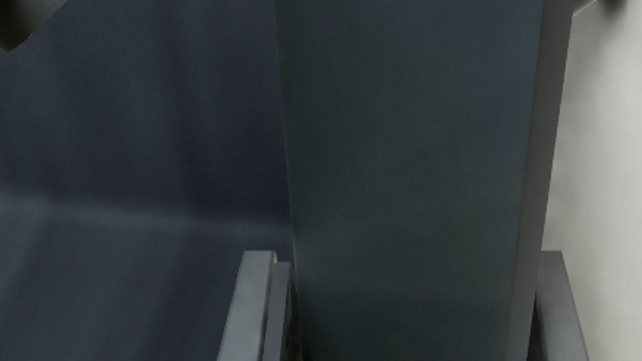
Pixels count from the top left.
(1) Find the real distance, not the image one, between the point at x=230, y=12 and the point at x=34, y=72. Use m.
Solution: 0.39 m
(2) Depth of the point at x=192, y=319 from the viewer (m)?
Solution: 1.84 m
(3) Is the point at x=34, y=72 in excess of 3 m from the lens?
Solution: no
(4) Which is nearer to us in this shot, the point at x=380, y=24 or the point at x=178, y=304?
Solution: the point at x=380, y=24
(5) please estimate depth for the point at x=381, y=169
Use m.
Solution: 0.10 m
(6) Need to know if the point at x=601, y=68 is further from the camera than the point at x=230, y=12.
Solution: no
